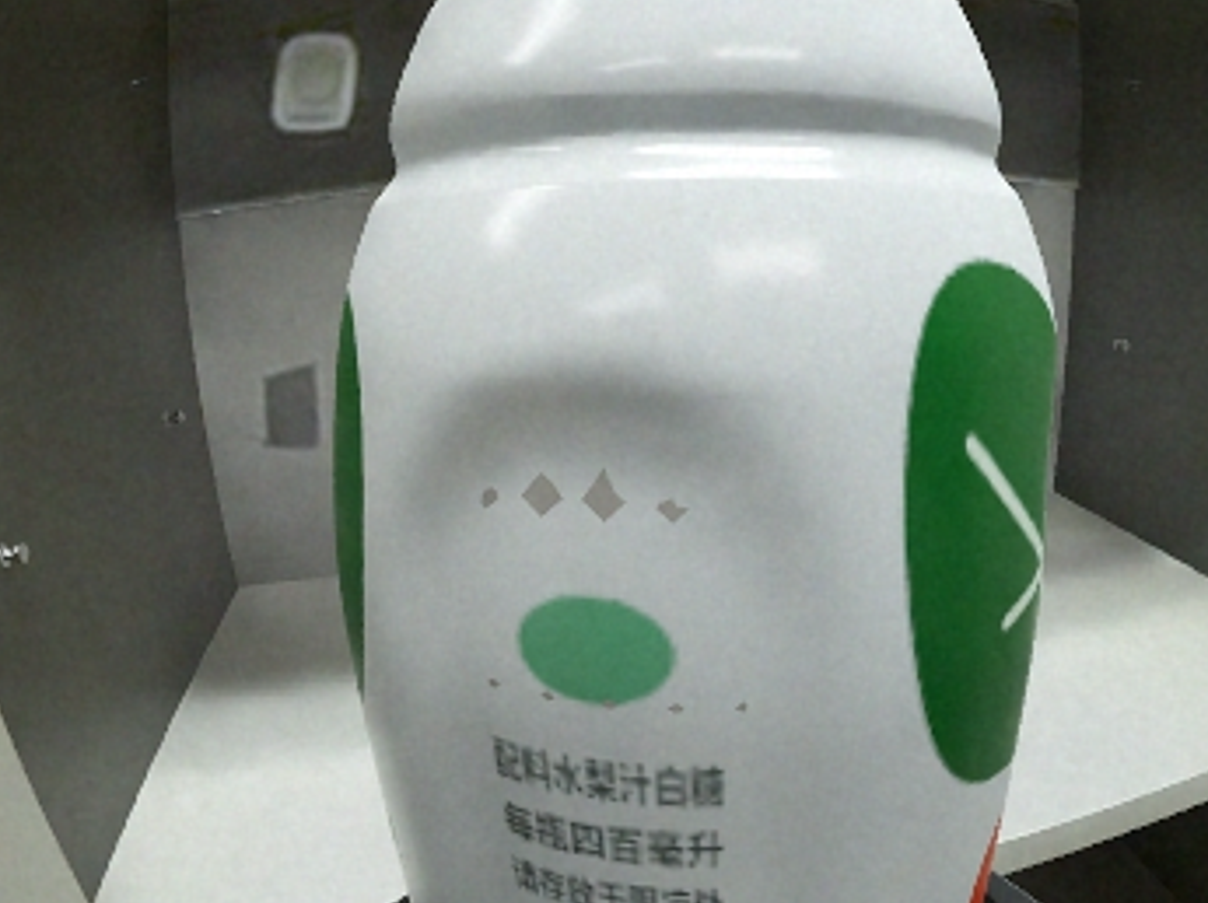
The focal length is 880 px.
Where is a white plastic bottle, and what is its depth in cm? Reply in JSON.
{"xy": [789, 568], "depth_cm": 4.8}
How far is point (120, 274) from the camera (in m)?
0.30
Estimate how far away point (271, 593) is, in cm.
44.0
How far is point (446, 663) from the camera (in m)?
0.05
